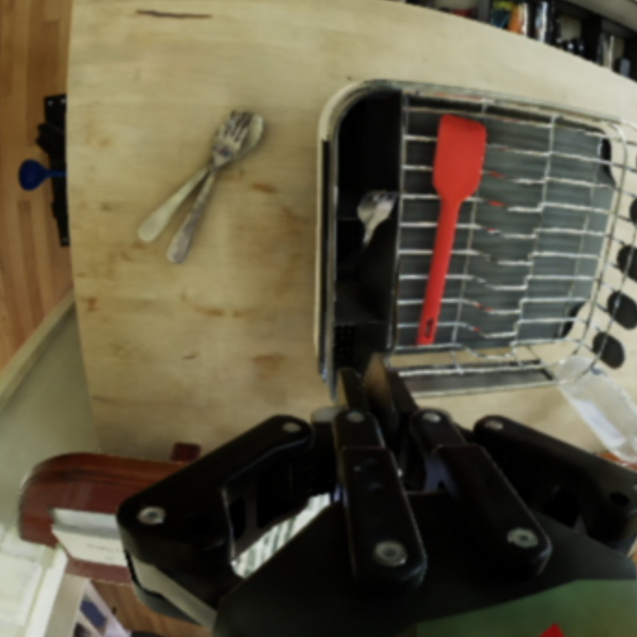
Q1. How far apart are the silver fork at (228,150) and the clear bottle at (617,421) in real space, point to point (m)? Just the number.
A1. 0.592

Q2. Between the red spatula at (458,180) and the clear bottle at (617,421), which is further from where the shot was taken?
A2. clear bottle

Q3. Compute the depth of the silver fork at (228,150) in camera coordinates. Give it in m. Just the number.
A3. 0.443

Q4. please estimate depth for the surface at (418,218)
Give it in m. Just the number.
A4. 0.475

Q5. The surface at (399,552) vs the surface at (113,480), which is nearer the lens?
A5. surface at (399,552)

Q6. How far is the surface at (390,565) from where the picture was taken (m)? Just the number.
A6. 0.064

